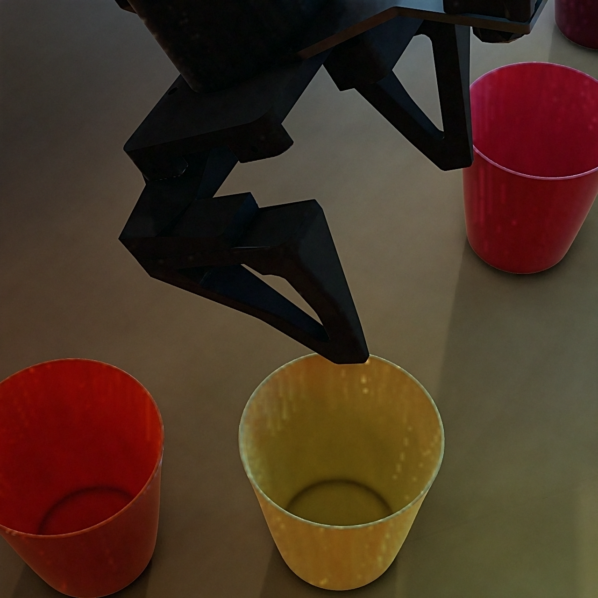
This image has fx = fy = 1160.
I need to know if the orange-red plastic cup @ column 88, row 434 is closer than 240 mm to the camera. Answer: no
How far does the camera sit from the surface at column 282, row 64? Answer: 348 mm
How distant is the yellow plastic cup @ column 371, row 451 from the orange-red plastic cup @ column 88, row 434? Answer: 119 mm
